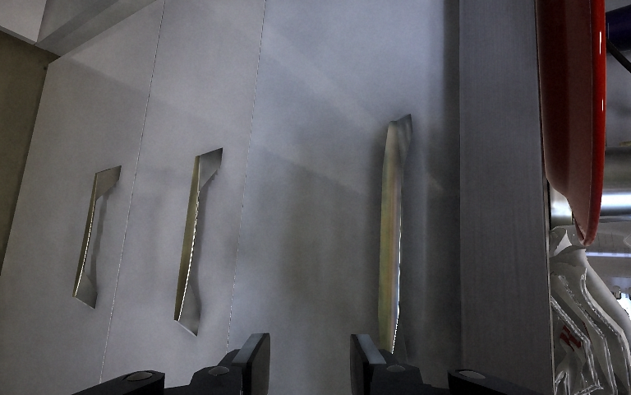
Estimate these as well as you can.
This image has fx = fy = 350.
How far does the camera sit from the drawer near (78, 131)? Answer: I'd estimate 56.1cm.
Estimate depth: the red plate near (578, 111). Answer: Close to 17.8cm.
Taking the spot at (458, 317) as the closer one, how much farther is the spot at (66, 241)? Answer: Around 30.2cm, I think.
